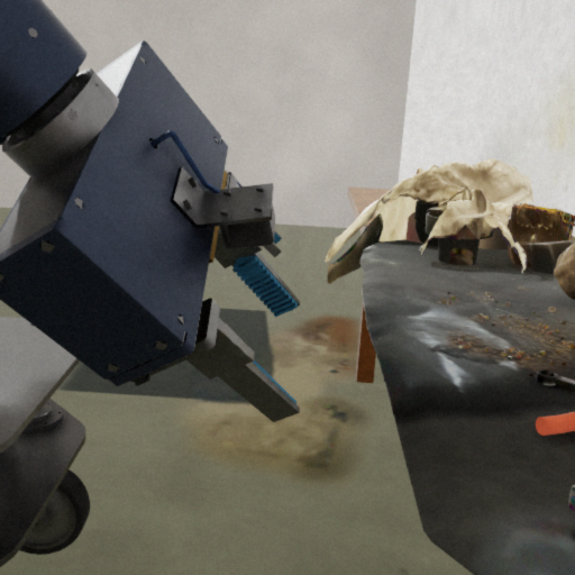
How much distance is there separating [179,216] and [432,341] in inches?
17.56

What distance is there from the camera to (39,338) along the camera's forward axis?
100.8 centimetres

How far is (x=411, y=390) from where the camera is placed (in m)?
0.555

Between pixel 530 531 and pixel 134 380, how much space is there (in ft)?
0.841

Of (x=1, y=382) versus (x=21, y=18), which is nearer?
(x=21, y=18)

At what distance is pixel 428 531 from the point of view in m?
0.383

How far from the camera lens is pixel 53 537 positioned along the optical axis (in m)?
1.089

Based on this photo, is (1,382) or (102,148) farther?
(1,382)

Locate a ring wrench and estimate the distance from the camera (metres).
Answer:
[553,379], 0.572 metres

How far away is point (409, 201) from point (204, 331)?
3.245 feet

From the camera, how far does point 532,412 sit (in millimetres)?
522

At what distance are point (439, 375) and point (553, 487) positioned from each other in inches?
7.04

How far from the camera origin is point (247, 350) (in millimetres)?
305

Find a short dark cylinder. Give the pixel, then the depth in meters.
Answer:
[464,252], 1.004 meters

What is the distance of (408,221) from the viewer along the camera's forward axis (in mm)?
1179

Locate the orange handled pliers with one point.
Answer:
[553, 425]

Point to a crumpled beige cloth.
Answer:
(480, 186)

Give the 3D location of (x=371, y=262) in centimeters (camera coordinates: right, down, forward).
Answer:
(13.5, -4.1, 101.9)

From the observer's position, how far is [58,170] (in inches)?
9.98

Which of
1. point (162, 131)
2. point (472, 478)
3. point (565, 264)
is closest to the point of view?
point (162, 131)

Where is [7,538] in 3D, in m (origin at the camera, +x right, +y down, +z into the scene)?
(-0.339, 0.304, 0.765)
